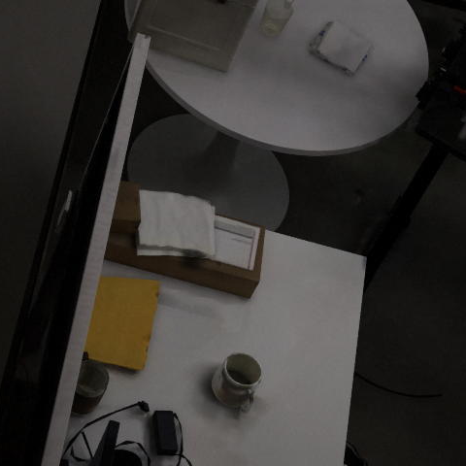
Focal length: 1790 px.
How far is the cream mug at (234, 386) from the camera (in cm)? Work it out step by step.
True span ~ 13.3 cm
Edges: (226, 404), (250, 355)
Apparent span = sqrt((250 - 226)**2 + (404 - 355)**2) = 55 px
Distance from the camera = focal length * true span / apparent span = 1790 * 13.3 / 55 = 432.9 cm
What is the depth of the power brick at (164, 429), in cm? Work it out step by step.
True span ~ 11.0 cm
Edges: (162, 410), (167, 455)
Apparent span = sqrt((167 - 162)**2 + (455 - 410)**2) = 45 px
Distance from the camera = focal length * true span / apparent span = 1790 * 11.0 / 45 = 437.6 cm
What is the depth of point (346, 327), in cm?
456.8
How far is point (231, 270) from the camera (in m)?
4.473
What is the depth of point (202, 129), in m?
5.833
